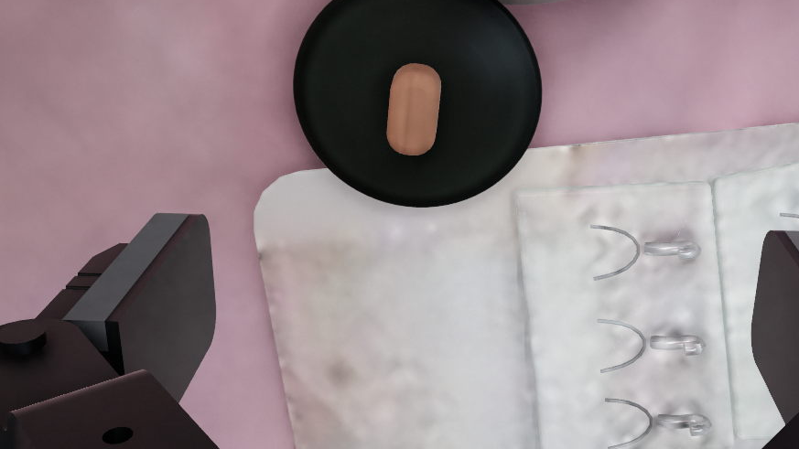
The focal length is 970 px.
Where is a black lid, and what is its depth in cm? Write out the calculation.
Location: (413, 76)
Edge pixels: (298, 49), (534, 132)
Apparent size = √((534 − 298)² + (132 − 49)²) = 250 px
Actual size ≈ 5.9 cm
Distance = focal length × actual size / apparent size = 970 × 5.9 / 250 = 22.9 cm
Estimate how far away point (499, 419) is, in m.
0.264
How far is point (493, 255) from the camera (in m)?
0.255
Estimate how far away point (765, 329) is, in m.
0.145
